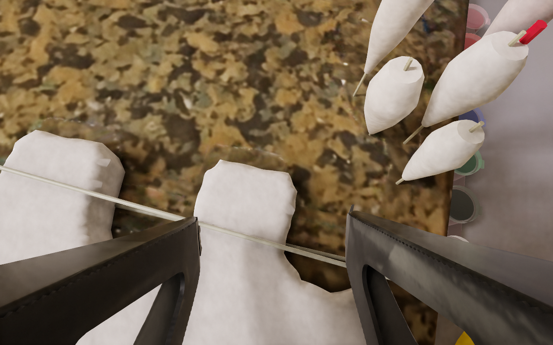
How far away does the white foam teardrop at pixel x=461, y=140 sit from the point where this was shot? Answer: 9.8 cm
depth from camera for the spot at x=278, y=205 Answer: 12.2 cm
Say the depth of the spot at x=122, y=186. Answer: 14.1 cm
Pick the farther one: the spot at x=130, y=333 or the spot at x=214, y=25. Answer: The spot at x=214, y=25
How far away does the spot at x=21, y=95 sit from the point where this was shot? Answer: 15.5 cm
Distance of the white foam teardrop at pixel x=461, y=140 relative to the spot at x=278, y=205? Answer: 6.8 cm
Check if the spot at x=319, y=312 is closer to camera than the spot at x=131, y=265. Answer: No
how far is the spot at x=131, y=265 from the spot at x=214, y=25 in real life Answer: 16.7 cm
